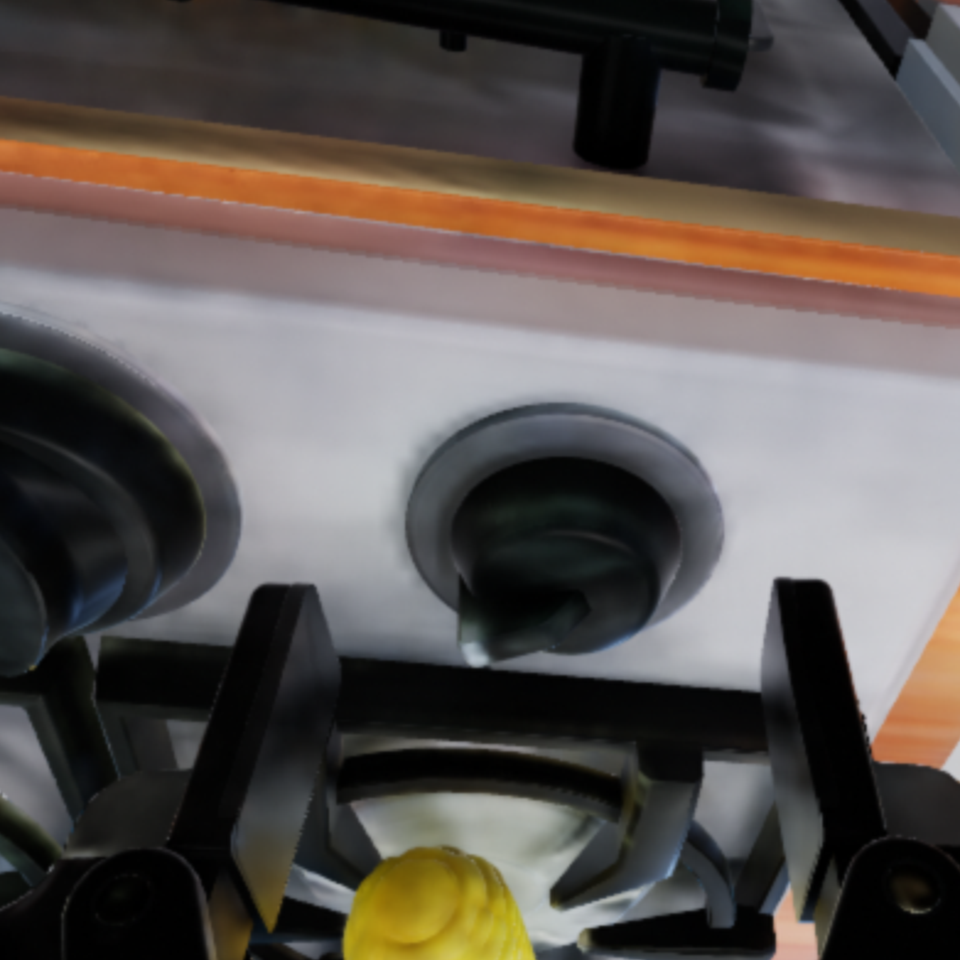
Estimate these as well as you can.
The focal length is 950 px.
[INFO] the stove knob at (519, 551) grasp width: 0.034 meters
